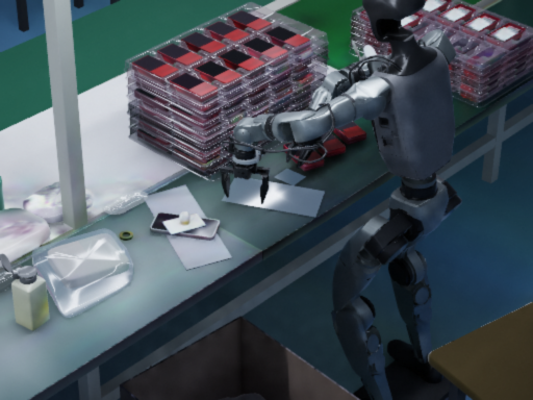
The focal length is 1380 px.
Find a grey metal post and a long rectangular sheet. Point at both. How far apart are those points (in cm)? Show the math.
Grey metal post: at (66, 66), depth ~ 304.8 cm
Long rectangular sheet: at (195, 251), depth ~ 321.5 cm
Difference across the image ~ 49.8 cm
Depth difference = 321.5 - 304.8 = 16.7 cm
Total distance = sqrt(difference across the image**2 + depth difference**2) = sqrt(49.8**2 + 16.7**2) = 52.5 cm
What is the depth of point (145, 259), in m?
3.19
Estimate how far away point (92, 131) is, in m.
3.65
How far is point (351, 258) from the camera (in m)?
3.49
